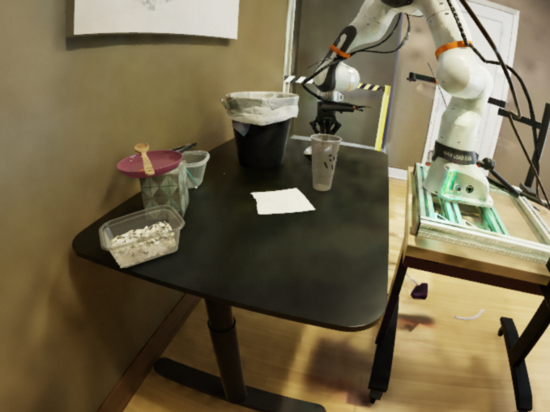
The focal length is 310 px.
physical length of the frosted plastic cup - 18.7 centimetres
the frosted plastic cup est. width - 7.6 centimetres
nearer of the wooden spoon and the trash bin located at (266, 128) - The wooden spoon
